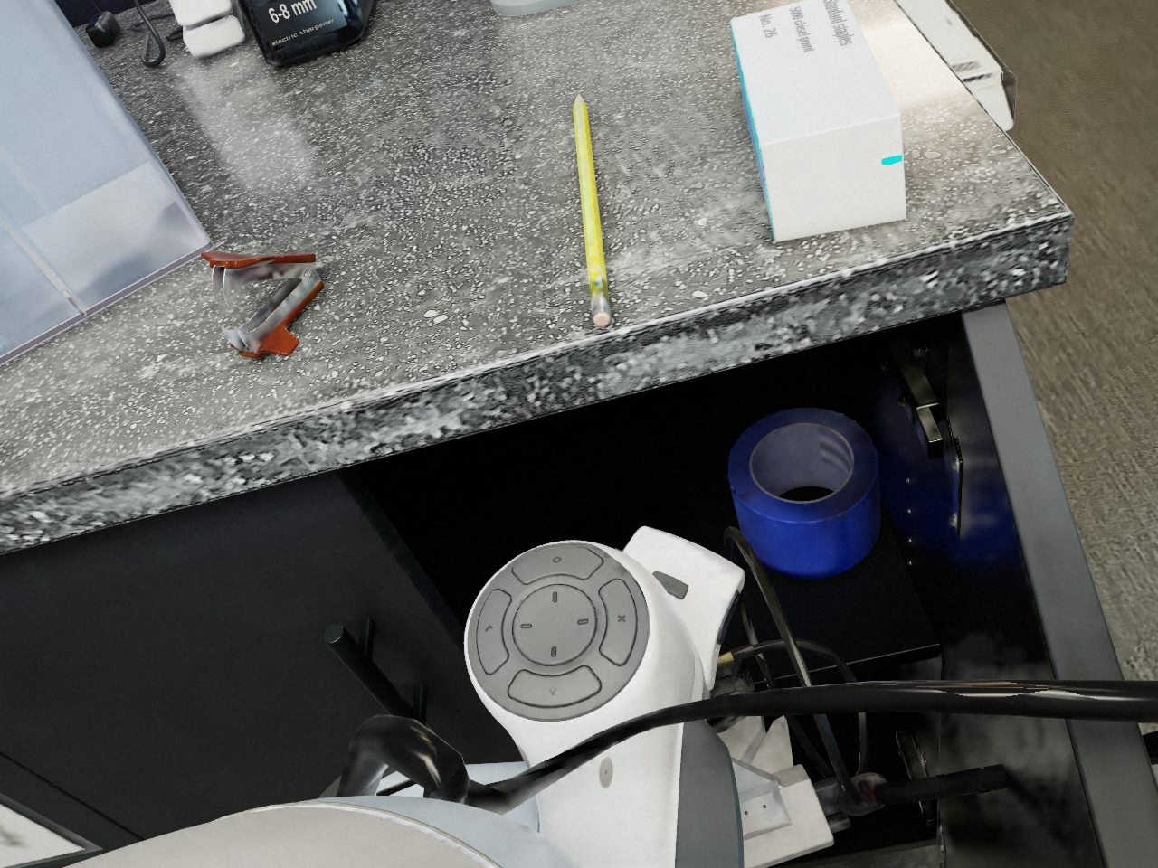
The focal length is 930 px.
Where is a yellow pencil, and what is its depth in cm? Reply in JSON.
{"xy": [579, 114], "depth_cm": 48.5}
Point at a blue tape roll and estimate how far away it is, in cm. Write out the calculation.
Position in the image: (854, 473)
Edges: (800, 407), (807, 579)
Span in the image = √((807 − 800)² + (579 − 407)²) = 172 px
Real span ≈ 13.1 cm
Depth = focal length × real span ÷ span in the image = 930 × 13.1 ÷ 172 = 70.8 cm
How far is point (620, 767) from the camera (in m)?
0.331
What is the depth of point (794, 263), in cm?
37.1
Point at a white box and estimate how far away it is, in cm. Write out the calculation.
Position in the image: (821, 100)
Edges: (750, 133), (894, 100)
Span in the image = √((894 − 750)² + (133 − 100)²) = 148 px
Real span ≈ 5.8 cm
Depth = focal length × real span ÷ span in the image = 930 × 5.8 ÷ 148 = 36.4 cm
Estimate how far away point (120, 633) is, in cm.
51.2
